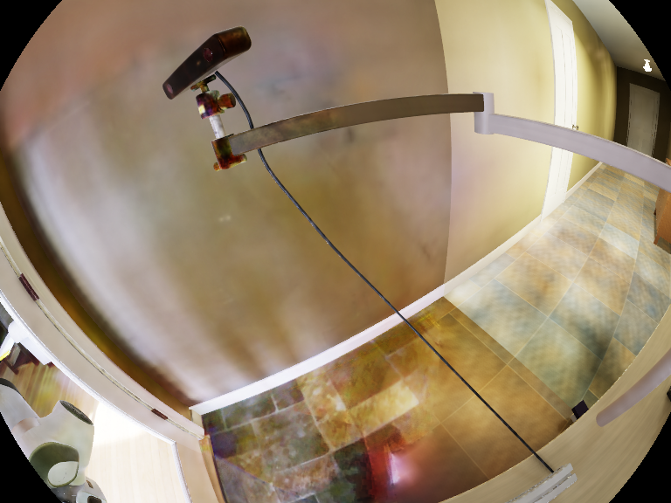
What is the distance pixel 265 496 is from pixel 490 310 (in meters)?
1.56

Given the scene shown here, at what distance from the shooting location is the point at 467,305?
4.647ft

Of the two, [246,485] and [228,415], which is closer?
[246,485]

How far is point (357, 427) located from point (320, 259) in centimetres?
78.6

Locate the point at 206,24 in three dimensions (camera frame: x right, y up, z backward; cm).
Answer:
(-34.8, 61.4, -43.3)

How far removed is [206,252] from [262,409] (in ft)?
2.89

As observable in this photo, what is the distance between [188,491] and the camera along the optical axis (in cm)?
55.4

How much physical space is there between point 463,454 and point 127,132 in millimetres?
1646

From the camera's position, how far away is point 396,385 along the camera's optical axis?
3.660 ft

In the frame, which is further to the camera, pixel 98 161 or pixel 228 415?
pixel 228 415

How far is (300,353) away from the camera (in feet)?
3.86

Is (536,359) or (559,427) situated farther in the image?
(536,359)

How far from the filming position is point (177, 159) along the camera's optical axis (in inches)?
23.18

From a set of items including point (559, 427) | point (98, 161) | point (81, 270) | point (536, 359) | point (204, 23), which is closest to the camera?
point (204, 23)

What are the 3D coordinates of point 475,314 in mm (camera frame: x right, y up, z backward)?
(839, -379, -1344)

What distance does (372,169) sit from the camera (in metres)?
0.89

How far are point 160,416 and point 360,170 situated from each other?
1.30 m

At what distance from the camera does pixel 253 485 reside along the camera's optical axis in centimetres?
76.7

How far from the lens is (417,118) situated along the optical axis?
2.829ft

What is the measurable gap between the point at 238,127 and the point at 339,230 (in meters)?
0.51

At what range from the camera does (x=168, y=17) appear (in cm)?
36.9

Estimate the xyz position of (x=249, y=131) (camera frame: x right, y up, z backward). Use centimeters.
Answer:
(-9.6, 13.4, -25.3)

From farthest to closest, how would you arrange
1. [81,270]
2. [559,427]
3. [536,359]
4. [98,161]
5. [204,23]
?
[536,359] → [559,427] → [81,270] → [98,161] → [204,23]
